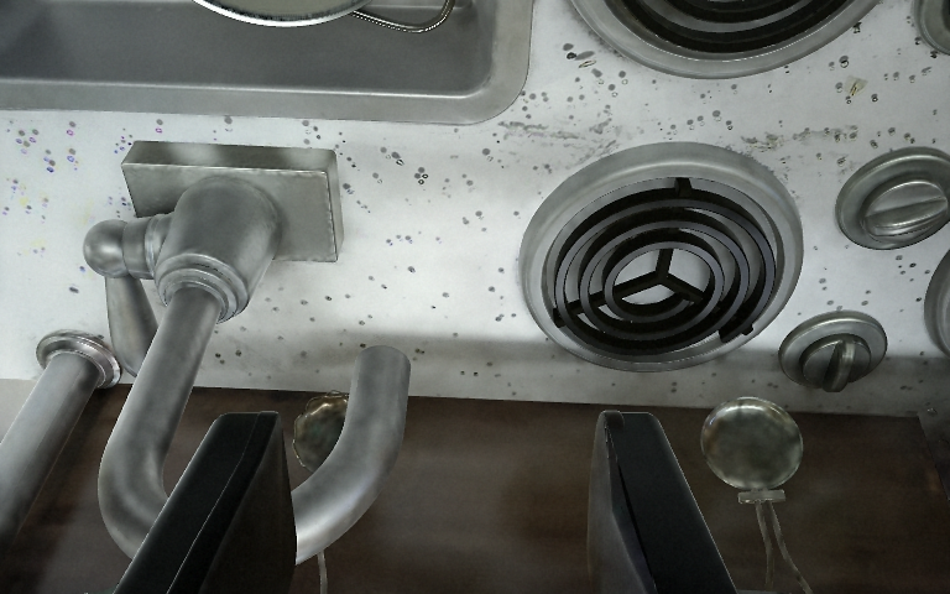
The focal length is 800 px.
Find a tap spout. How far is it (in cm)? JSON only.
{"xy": [128, 444], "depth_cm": 25.3}
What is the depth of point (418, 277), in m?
0.401
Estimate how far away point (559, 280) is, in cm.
37.6
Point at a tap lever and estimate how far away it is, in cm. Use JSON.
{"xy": [128, 311], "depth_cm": 34.9}
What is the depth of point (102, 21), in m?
0.367
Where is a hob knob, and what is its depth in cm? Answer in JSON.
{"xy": [843, 354], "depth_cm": 40.1}
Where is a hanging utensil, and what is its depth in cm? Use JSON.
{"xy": [741, 448], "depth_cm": 36.5}
